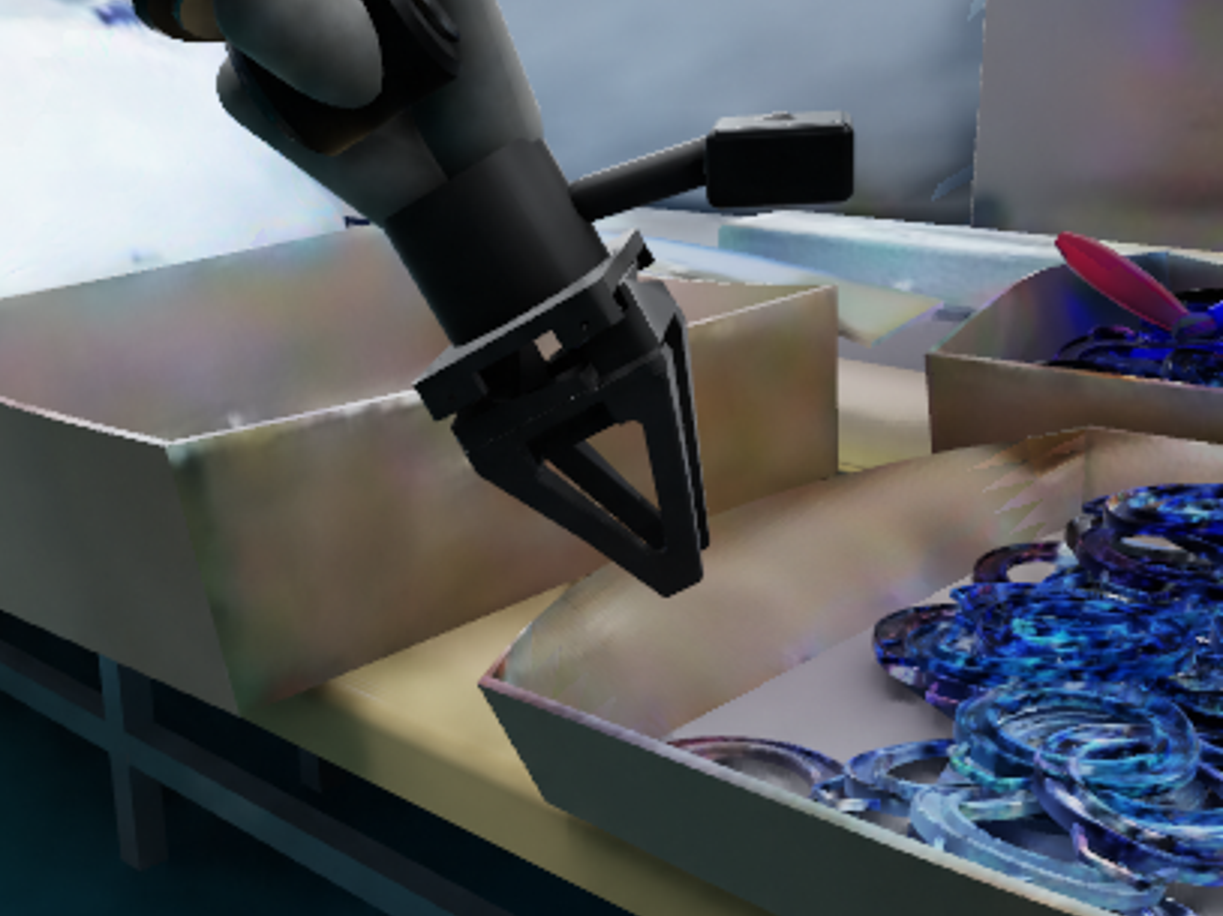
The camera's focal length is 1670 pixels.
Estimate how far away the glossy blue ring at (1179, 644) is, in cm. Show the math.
Physical span: about 7.3 cm
Edges: (974, 638), (1195, 638)
Apparent span = 1195 - 974 = 221 px
Depth = focal length * physical span / apparent span = 1670 * 7.3 / 221 = 55.2 cm
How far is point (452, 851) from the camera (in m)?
1.982
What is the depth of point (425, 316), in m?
1.013
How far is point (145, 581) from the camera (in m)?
0.618
